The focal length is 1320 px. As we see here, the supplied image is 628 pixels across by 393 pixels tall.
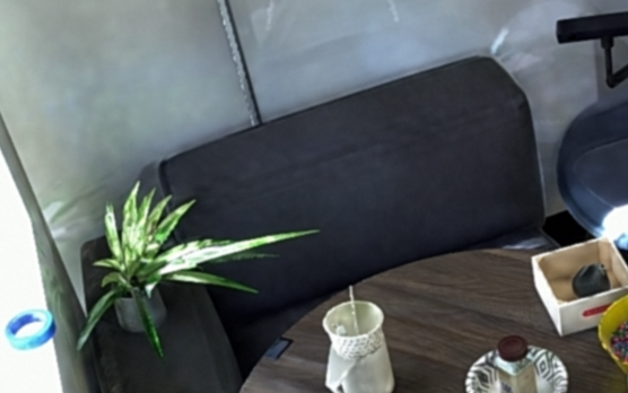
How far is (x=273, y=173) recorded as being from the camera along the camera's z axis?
310.5 cm

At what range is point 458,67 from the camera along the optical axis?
3.291 m

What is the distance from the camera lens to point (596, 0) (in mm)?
3411

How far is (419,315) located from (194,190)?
107.7cm

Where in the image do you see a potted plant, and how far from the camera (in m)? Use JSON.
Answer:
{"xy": [141, 315], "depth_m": 2.773}

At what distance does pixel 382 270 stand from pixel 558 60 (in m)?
0.746

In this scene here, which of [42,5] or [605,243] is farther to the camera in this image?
[42,5]

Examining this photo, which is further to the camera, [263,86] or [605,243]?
[263,86]

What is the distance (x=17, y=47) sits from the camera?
9.964 ft

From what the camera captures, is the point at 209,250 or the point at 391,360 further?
the point at 209,250

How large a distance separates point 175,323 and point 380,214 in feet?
1.847

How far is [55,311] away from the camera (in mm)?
2822

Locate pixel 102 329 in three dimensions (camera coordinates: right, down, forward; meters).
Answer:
(-0.475, 0.299, 2.996)

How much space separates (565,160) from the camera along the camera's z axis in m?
3.485

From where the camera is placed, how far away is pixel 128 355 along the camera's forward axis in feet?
9.538

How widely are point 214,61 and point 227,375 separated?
2.609 ft

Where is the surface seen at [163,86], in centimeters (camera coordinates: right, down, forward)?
(-35.8, -26.1, 319.0)

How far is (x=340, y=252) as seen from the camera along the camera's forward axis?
319.5 cm
